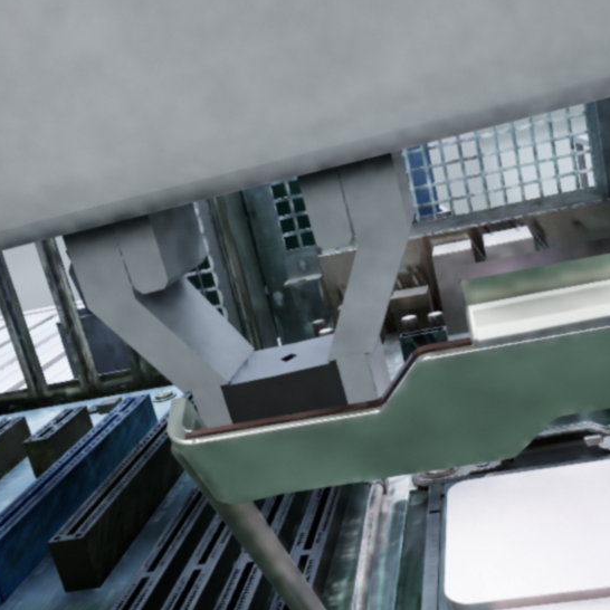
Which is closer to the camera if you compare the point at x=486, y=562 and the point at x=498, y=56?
The point at x=498, y=56.
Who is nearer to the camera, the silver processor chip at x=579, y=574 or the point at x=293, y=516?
The silver processor chip at x=579, y=574.
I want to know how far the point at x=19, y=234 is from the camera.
0.120m.
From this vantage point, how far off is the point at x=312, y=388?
0.127m.
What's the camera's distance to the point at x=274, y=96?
0.107m.
